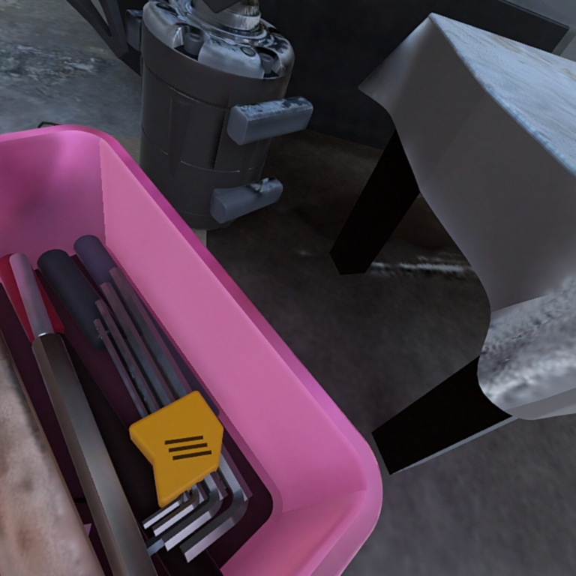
the point at 75,331 depth estimate (millimetres): 281
the point at 226,379 or the point at 337,118 nearer camera: point at 226,379
spatial distance the point at 105,322 to the point at 53,168 (millimetres): 118
the point at 53,168 z distance from camera (millimetres): 266
point-to-point distance the point at 75,331–the point at 226,379 (millimetres): 126
lens-to-point at 205,499 distance (millimetres): 212
